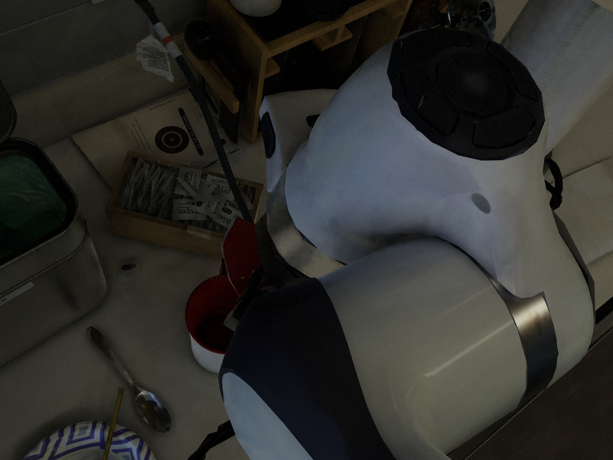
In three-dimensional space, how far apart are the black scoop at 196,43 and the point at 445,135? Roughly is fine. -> Around 0.59 metres.
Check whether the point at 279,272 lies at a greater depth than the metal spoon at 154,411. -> no
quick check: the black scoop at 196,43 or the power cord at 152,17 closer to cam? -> The power cord is closer to the camera.
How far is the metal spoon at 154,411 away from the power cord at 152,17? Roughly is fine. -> It's about 0.44 metres.
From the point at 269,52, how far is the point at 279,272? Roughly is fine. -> About 0.39 metres apart.
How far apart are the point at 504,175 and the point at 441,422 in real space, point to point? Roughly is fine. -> About 0.10 metres.
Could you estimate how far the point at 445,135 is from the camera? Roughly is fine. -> Estimated at 0.24 metres.
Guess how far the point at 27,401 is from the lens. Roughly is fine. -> The depth is 0.69 metres.
